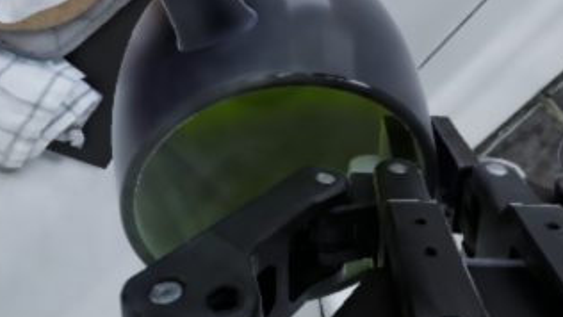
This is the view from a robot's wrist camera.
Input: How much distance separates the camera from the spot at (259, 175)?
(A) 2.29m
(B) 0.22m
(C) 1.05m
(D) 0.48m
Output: (B) 0.22m
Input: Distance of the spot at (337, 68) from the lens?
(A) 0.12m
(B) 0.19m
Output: (A) 0.12m
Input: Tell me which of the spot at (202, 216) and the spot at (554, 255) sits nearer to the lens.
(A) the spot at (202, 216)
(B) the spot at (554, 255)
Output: (B) the spot at (554, 255)
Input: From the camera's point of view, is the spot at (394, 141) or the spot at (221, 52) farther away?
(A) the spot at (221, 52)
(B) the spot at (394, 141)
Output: (B) the spot at (394, 141)
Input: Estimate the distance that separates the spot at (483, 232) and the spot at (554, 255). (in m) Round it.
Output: 0.03m
